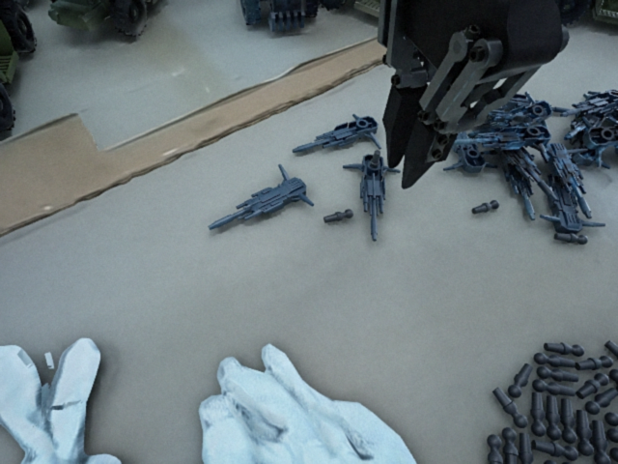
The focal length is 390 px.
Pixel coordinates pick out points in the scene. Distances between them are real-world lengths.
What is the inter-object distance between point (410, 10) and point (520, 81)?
61mm

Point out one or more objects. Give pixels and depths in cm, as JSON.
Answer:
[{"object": "peg", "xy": [596, 362], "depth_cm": 23.5}, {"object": "heaped toy gun", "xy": [520, 154], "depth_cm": 30.9}, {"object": "torn tan cardboard", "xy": [48, 180], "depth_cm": 29.7}]

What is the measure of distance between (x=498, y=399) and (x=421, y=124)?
161 mm

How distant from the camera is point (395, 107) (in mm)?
224

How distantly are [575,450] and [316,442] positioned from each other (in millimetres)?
138

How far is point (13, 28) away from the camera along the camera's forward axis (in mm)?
356

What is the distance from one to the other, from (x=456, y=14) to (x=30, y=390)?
0.271m

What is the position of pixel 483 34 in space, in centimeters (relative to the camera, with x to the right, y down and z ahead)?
(6.6, -7.4, 14.7)

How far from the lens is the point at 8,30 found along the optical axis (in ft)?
1.169

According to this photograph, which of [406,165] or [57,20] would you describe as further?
[57,20]

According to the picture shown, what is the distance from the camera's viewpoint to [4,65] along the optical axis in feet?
1.138

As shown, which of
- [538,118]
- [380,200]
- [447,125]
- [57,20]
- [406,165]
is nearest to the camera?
[447,125]

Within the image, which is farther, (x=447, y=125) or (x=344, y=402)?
(x=344, y=402)

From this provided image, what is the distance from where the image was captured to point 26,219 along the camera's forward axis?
0.276 meters

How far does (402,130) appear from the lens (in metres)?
0.237

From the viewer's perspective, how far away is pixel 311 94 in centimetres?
37.0

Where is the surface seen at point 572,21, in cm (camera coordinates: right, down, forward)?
(30.9, -24.7, 46.0)

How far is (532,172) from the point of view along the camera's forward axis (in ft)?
0.991
